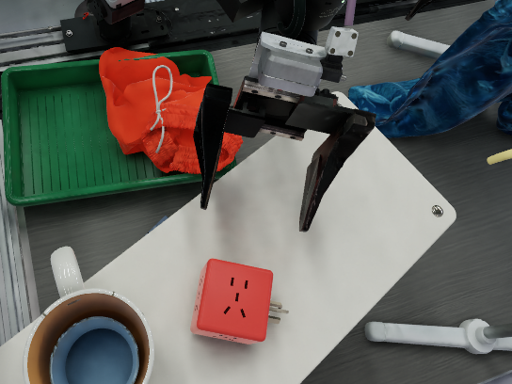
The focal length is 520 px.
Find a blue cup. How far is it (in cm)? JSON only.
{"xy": [105, 343], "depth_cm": 45.9}
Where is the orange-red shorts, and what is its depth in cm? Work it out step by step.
Position in the image: (141, 92)
Edge pixels: (146, 154), (156, 58)
Size in the image = sqrt((156 - 146)^2 + (154 - 58)^2) = 97 px
Real size ≈ 17.9 cm
Distance = focal length * real size / size in the image = 520 * 17.9 / 97 = 96.0 cm
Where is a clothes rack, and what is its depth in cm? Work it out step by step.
Position in the image: (469, 337)
Edge pixels: (471, 319), (471, 352)
Size in the image = 352 - 319 = 33 px
Real size ≈ 5.3 cm
Distance = focal length * real size / size in the image = 520 * 5.3 / 33 = 83.5 cm
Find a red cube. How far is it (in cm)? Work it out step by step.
Position in the image: (230, 310)
Edge pixels: (196, 294), (288, 313)
Size in the image = sqrt((288 - 196)^2 + (313 - 294)^2) = 94 px
Real size ≈ 8.5 cm
Distance = focal length * real size / size in the image = 520 * 8.5 / 94 = 47.0 cm
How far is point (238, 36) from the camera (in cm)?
108.2
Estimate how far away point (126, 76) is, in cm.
93.9
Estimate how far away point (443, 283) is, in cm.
90.9
